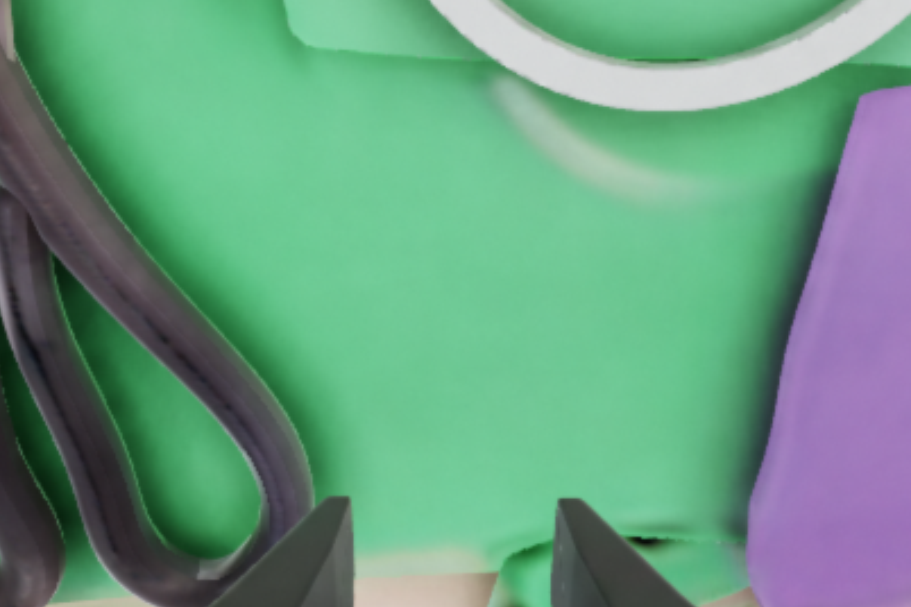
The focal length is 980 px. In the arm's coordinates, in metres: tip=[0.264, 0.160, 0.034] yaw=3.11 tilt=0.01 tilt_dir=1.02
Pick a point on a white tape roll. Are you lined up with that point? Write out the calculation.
White tape roll: pixel (642, 89)
Spot straight below the gripper: (457, 330)
Offset right in the image ≈ 0.024 m
Offset up in the image ≈ 0.044 m
Image right, in the arm's axes = (cos(yaw), sin(yaw)) = (cos(3.11), sin(3.11)) = (-1.000, 0.032)
Image up, in the arm's axes = (-sin(yaw), cos(yaw)) = (-0.032, -1.000)
Move = offset right × image right + offset up × image up = 0.024 × (-1.000, 0.032) + 0.044 × (-0.032, -1.000) = (-0.025, -0.043) m
Target = tip + move = (0.264, 0.160) + (-0.025, -0.043) = (0.239, 0.117) m
Distance to move = √((-0.025)² + (-0.043)²) = 0.050 m
Lined up (within 0.02 m)? 0.050 ≥ 0.02, so no
